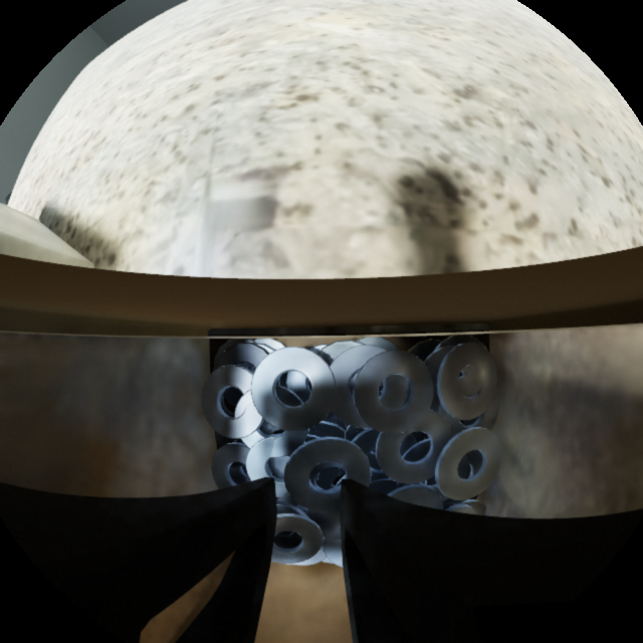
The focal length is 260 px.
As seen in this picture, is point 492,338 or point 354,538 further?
point 492,338

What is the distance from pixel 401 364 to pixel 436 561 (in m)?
0.059

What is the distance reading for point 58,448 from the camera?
0.026 meters

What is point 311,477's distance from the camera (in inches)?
2.59

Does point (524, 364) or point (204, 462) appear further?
point (204, 462)

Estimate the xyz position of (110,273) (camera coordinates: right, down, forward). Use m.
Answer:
(-0.014, -0.003, 0.013)

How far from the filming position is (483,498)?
0.067m

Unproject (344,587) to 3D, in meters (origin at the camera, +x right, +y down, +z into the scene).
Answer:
(0.009, 0.103, 0.062)

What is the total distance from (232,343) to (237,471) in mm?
48

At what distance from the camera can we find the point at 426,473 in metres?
0.063

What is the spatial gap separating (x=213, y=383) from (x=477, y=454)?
91 millimetres

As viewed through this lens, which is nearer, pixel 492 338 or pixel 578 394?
pixel 578 394

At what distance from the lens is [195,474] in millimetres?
72

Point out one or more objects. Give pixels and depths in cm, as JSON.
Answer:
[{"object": "silver metal hardware", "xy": [328, 498], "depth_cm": 6.1}]

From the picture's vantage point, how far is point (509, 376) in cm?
6.4

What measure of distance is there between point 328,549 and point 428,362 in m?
0.075

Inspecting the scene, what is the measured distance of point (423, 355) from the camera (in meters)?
0.077

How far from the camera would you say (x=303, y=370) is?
7.0 centimetres
